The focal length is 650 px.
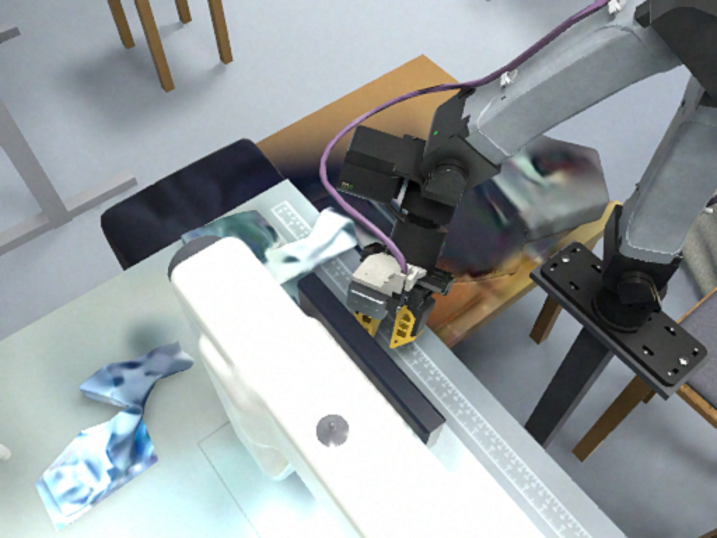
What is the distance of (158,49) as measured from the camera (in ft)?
6.283

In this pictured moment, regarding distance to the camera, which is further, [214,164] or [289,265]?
[214,164]

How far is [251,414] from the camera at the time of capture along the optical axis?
1.665 ft

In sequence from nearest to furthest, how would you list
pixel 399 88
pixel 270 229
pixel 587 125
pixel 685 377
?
pixel 685 377 → pixel 270 229 → pixel 399 88 → pixel 587 125

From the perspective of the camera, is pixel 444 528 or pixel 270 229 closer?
pixel 444 528

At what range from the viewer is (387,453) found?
457 millimetres

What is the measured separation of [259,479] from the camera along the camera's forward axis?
2.230ft

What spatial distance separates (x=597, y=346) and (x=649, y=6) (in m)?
0.476

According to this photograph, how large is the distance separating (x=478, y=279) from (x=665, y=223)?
46.8 centimetres

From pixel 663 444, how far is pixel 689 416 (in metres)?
0.099

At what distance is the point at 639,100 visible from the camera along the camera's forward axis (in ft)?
6.624

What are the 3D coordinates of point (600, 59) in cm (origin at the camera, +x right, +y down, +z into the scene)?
(17.9, -15.5, 48.4)

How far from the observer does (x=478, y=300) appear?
103.7 centimetres

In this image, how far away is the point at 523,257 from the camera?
1.095m

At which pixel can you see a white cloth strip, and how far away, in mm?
(294, 261), 817 mm

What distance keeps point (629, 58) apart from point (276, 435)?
389 millimetres

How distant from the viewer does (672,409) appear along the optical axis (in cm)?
146.6

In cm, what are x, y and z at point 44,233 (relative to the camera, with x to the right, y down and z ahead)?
(-83.4, -9.5, 173.5)
